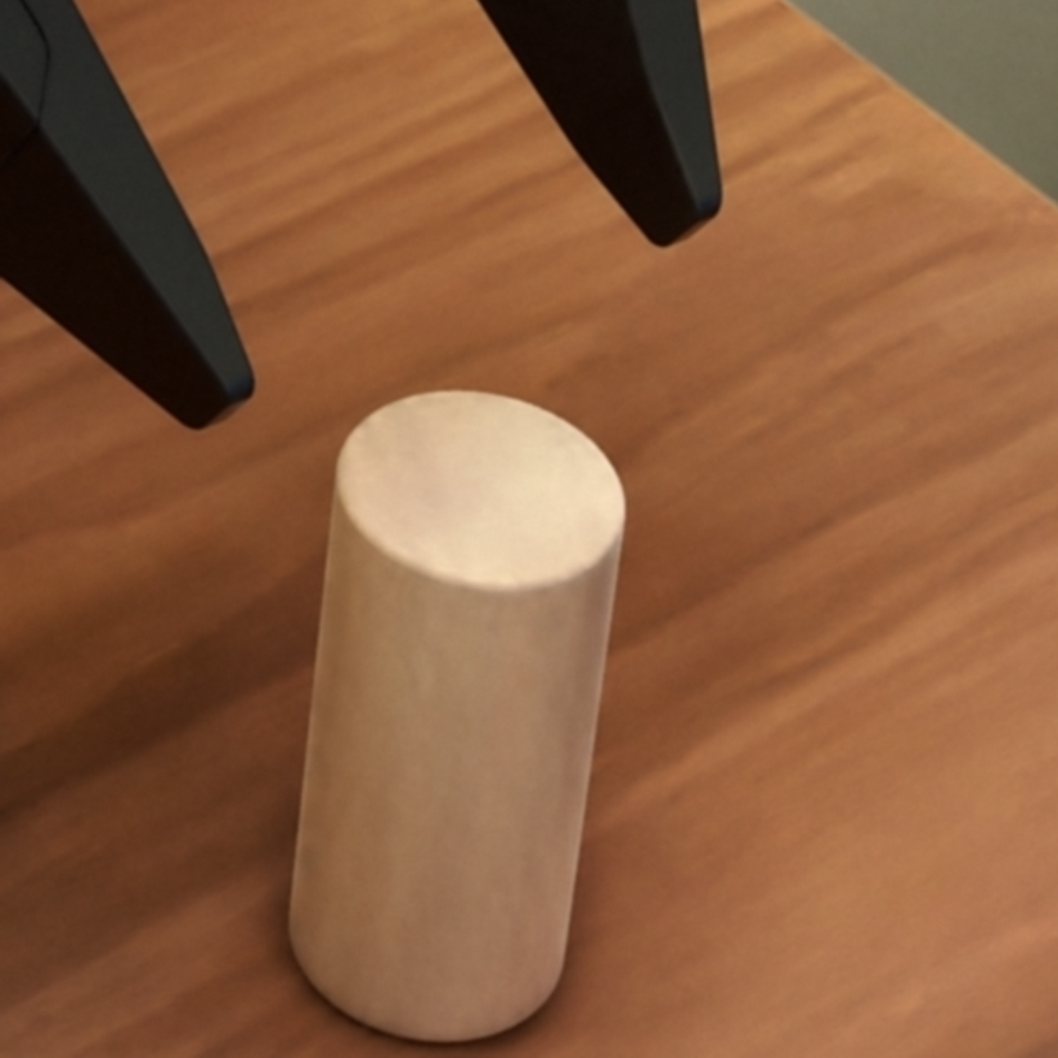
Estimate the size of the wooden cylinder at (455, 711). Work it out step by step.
Actual size ≈ 7.2 cm
Opposite edges: (419, 1039), (491, 394)
Apparent size = √((491 − 419)² + (1039 − 394)²) = 649 px
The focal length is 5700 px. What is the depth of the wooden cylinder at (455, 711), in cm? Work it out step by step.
Distance from the camera = focal length × actual size / apparent size = 5700 × 7.2 / 649 = 63.2 cm
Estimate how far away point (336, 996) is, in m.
0.63
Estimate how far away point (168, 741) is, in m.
0.66
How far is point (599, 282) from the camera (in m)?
0.73
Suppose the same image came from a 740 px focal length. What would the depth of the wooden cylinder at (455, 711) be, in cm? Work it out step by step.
Distance from the camera = focal length × actual size / apparent size = 740 × 7.2 / 649 = 8.2 cm
